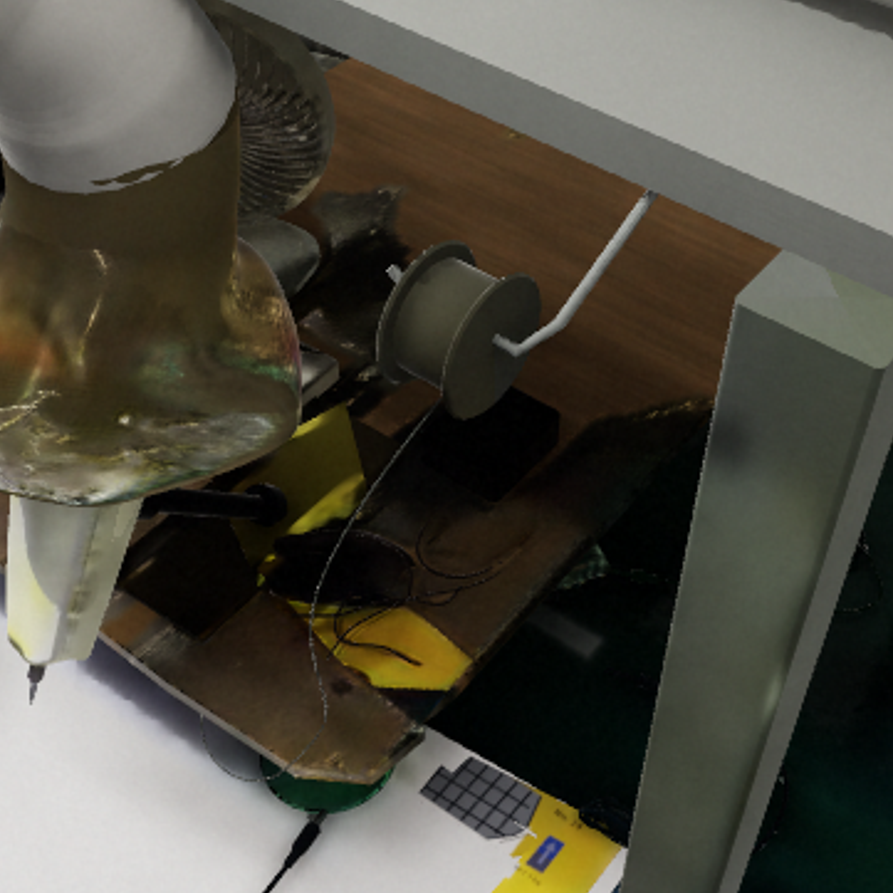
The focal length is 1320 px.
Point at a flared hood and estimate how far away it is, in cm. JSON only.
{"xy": [196, 382], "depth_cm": 55.3}
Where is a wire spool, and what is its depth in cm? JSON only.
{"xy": [434, 345], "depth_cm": 42.9}
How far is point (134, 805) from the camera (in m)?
0.73
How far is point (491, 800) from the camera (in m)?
0.75
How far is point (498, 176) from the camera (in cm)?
103.9
